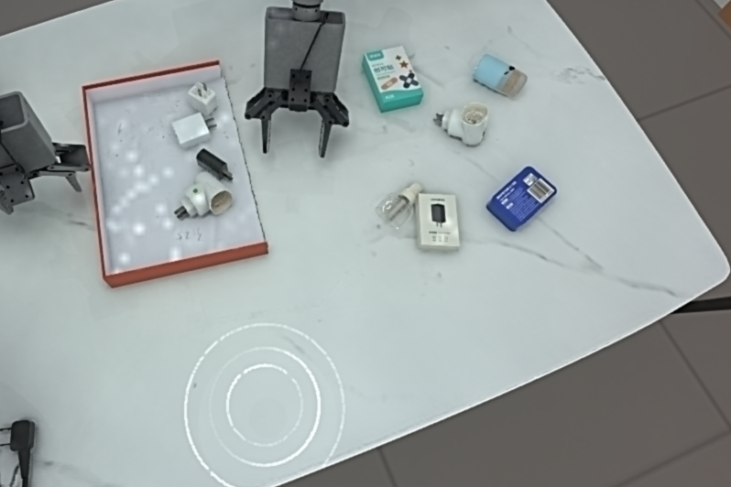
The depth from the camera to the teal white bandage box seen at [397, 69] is 94 centimeters.
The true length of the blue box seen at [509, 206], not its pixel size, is 9 centimeters.
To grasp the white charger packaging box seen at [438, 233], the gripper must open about 6 centimeters.
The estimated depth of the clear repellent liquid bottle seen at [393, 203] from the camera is 84 centimeters.
